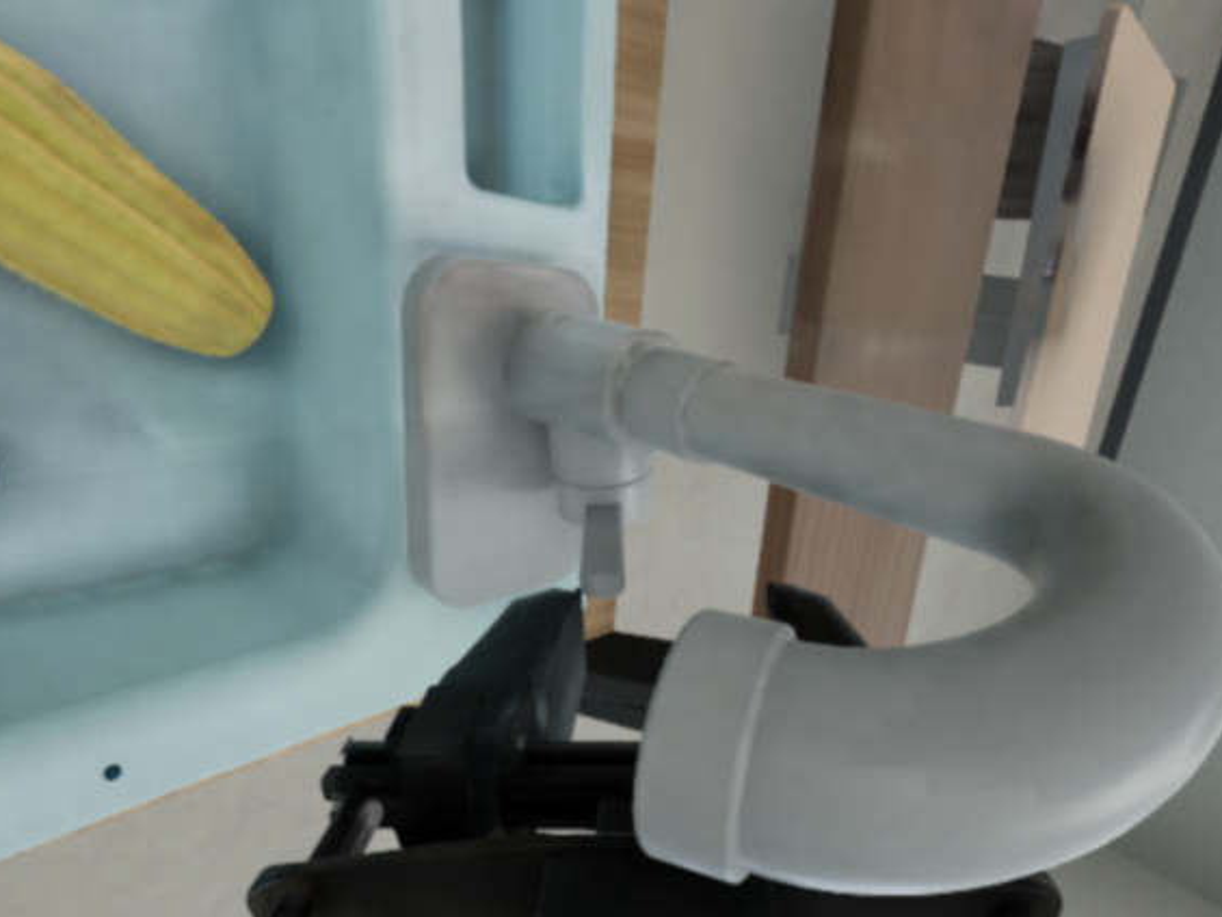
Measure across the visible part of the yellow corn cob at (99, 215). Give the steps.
Physical span ≈ 3.4 cm
Opposite edges: (37, 285), (147, 162)
Span in pixels = sqrt((147 - 37)^2 + (285 - 162)^2) = 165 px
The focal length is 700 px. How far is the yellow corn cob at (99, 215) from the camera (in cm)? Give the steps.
Depth = focal length * physical span / span in pixels = 700 * 3.4 / 165 = 14.4 cm
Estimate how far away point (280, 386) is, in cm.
19.4
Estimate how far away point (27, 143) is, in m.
0.125
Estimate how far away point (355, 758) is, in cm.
11.3
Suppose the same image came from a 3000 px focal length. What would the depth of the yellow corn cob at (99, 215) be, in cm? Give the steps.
Depth = focal length * physical span / span in pixels = 3000 * 3.4 / 165 = 61.8 cm
